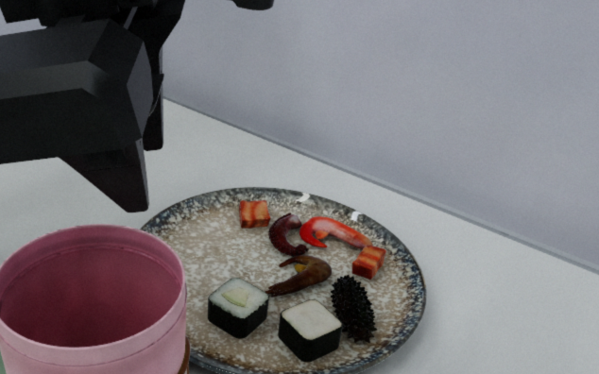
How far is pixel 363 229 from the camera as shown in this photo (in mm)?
625

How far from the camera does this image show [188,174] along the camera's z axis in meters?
0.718

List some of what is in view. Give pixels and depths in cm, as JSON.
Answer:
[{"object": "dark red curved food", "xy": [290, 223], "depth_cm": 60.6}, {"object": "black spiky food", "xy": [350, 309], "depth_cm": 49.6}, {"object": "brown curved food", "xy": [310, 269], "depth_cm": 54.6}, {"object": "pink cup", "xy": [105, 299], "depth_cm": 37.8}, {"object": "orange shrimp", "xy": [347, 234], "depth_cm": 60.2}]

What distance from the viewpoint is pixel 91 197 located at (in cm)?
64.9

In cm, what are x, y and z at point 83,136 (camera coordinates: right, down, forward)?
(-6.6, -1.5, 17.3)

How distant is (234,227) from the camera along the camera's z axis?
2.004 feet

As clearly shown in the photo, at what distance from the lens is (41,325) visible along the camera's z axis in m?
0.354

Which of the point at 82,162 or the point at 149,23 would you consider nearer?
the point at 82,162

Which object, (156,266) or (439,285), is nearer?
(156,266)

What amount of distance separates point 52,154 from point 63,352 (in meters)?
0.129

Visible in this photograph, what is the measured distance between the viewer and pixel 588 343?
21.52 inches

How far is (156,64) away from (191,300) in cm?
27.1

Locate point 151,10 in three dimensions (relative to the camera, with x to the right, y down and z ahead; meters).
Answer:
(-0.072, -0.086, 0.283)

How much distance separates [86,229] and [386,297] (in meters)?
0.296

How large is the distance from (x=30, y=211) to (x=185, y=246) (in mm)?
189

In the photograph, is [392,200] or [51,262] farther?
[392,200]

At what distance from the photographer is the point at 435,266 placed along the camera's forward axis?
0.616m

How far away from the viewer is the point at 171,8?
0.944 feet
